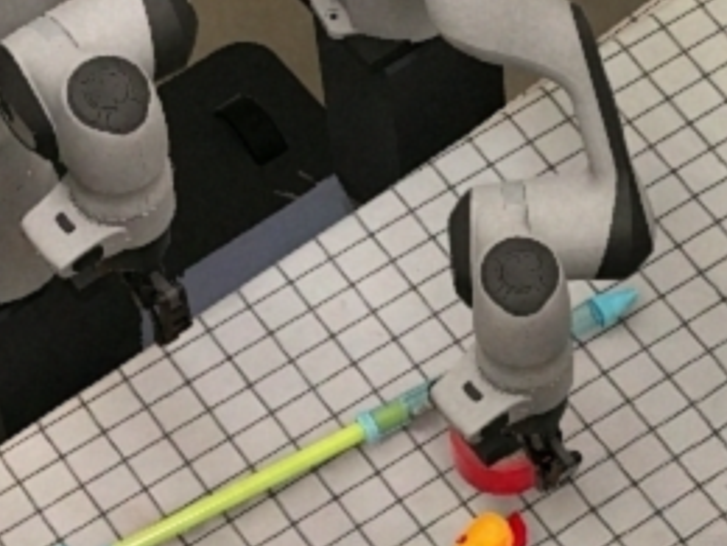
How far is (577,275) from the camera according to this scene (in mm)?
3430

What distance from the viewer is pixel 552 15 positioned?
3.332 meters

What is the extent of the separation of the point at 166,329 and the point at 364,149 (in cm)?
81.1

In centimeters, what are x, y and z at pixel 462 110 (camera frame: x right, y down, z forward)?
(10.4, -17.1, 406.2)

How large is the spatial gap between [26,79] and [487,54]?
40.8cm

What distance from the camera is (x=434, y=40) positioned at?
3.945 metres

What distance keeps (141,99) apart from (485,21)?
0.334 m

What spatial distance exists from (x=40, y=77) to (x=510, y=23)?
414mm

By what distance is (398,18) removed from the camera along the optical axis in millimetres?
3903

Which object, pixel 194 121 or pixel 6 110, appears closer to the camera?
pixel 6 110

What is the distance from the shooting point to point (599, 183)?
11.165 feet

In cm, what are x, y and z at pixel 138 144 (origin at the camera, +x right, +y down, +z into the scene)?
(-18.4, -10.5, 316.3)

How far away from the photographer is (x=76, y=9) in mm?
3238

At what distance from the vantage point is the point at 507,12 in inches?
130.34

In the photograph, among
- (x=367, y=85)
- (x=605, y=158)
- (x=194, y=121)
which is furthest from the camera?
(x=194, y=121)

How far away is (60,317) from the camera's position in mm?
3857

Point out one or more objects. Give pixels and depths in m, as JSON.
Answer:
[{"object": "blue tube toy", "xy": [141, 541], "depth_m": 3.623}]

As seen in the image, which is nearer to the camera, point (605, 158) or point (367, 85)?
point (605, 158)
